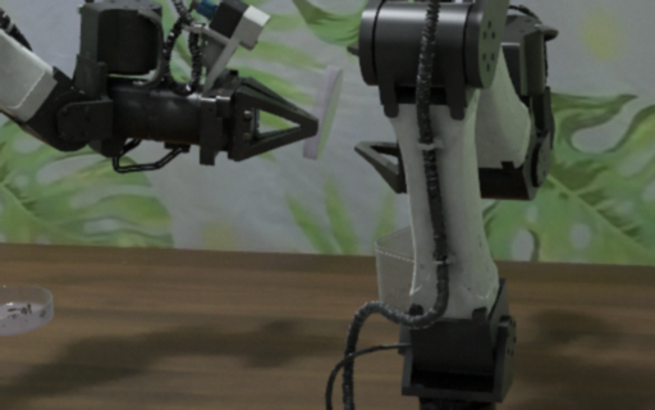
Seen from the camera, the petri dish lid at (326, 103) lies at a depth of 1.96 meters.
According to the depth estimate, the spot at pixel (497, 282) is 1.68 meters from the camera.
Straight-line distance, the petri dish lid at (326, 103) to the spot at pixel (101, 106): 0.21 meters.
